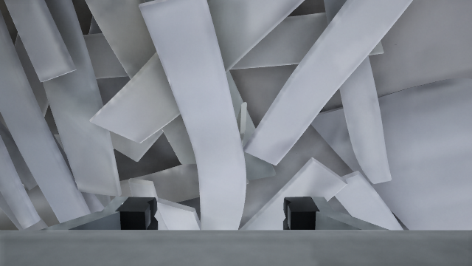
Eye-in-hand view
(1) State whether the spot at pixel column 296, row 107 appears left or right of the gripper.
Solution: right
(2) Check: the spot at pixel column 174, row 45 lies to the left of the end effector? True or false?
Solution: True.
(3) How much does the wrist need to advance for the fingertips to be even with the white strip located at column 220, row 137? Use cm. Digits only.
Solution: 6.5
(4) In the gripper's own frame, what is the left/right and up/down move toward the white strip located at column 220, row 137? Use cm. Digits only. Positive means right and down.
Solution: -0.3, -1.8
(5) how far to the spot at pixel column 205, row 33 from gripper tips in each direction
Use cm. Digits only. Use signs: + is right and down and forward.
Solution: -0.8, -7.1, 3.4
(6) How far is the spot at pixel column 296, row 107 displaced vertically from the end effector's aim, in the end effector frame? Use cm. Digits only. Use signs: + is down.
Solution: -3.4
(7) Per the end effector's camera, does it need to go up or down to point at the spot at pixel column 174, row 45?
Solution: up
